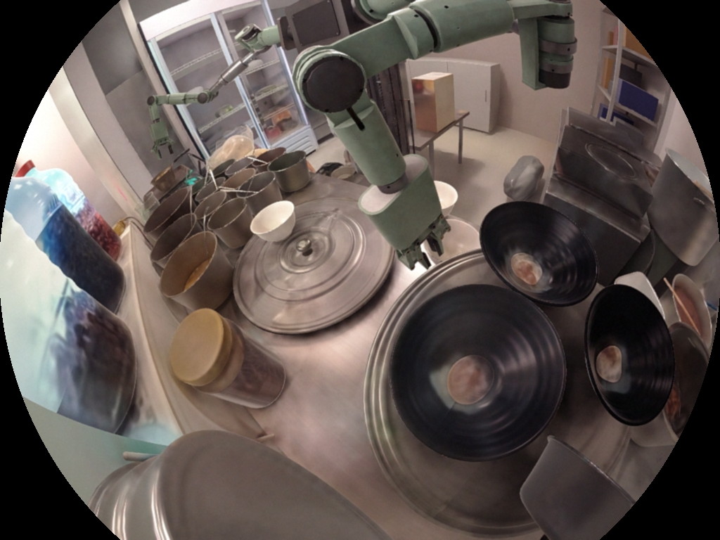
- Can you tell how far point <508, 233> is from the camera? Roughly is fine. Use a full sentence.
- The photo places point <508, 233> at a depth of 13 inches.
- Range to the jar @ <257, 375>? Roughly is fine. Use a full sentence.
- The jar @ <257, 375> appears at a camera distance of 13 inches.
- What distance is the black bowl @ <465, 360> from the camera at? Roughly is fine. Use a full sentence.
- From the viewpoint of this photo, the black bowl @ <465, 360> is 10 inches away.
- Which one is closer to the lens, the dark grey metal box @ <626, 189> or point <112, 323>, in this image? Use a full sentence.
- When the dark grey metal box @ <626, 189> and point <112, 323> are compared by distance to the camera, the closer is point <112, 323>.
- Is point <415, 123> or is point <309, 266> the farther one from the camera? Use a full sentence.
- Of point <415, 123> and point <309, 266>, the one with the larger depth is point <415, 123>.
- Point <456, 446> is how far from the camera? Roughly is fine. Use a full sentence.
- The distance from the camera to point <456, 446> is 7 inches.
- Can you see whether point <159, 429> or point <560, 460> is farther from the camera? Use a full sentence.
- Comparing point <560, 460> and point <159, 429>, the more distant object is point <159, 429>.
